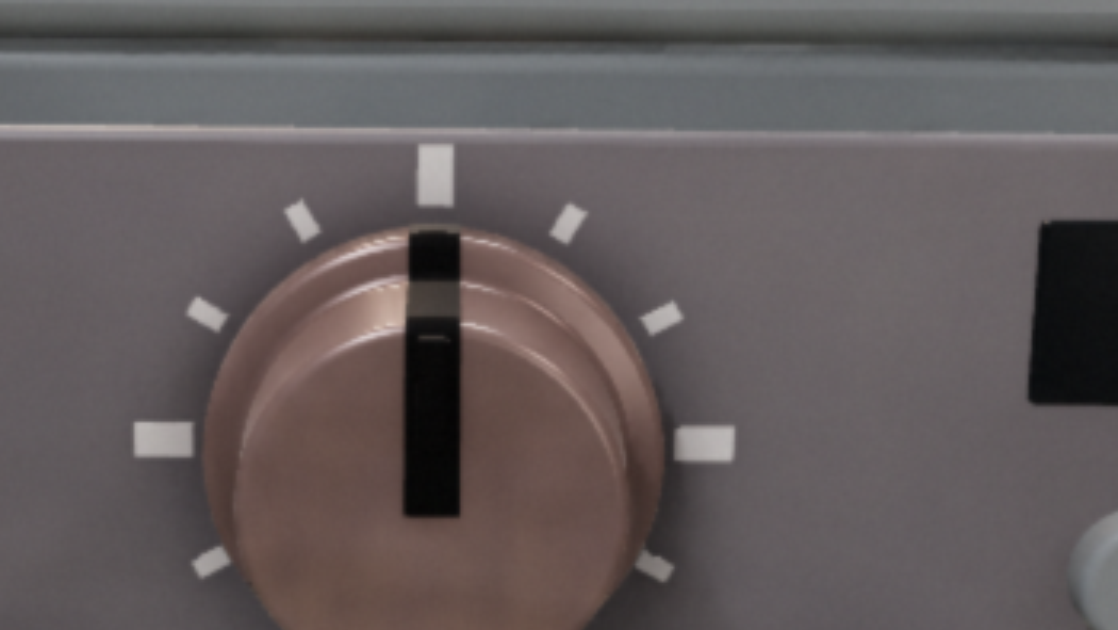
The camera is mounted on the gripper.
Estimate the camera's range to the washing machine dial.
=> 13 centimetres
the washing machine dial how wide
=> 5 centimetres
